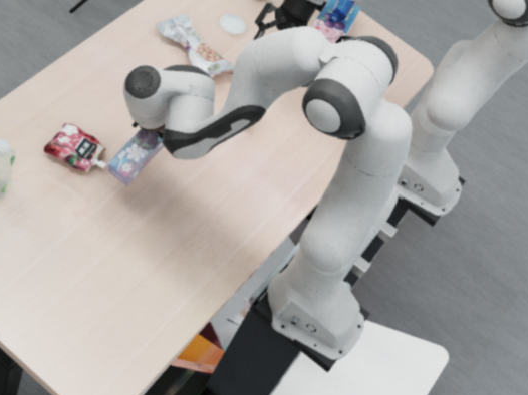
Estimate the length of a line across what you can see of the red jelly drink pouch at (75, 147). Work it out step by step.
Actual size ≈ 10.7 cm
Opposite edges: (55, 136), (97, 159)
Apparent size = √((97 - 55)² + (159 - 136)²) = 48 px
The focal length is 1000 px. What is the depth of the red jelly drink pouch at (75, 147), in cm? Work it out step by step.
Depth = focal length × actual size / apparent size = 1000 × 10.7 / 48 = 222.9 cm
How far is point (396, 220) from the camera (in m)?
2.510
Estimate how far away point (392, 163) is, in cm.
174.2
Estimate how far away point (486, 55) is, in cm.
211.9
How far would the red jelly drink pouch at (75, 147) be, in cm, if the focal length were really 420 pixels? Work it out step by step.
Depth = focal length × actual size / apparent size = 420 × 10.7 / 48 = 93.6 cm
